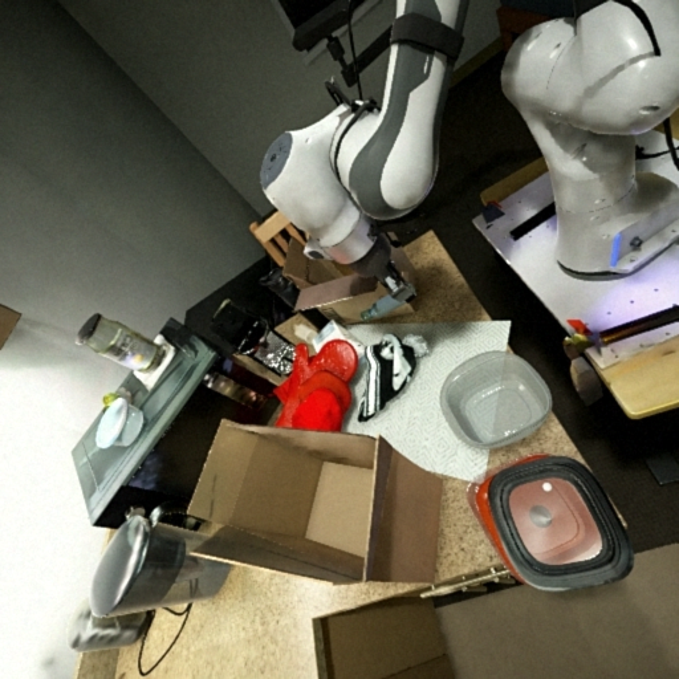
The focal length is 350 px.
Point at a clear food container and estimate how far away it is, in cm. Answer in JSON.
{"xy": [501, 395], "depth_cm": 72.7}
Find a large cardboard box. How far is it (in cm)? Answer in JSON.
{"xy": [321, 532], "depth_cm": 79.3}
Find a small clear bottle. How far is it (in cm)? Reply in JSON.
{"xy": [368, 314], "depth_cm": 71.5}
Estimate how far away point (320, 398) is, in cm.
84.1
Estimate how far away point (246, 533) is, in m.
0.61
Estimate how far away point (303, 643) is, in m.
0.71
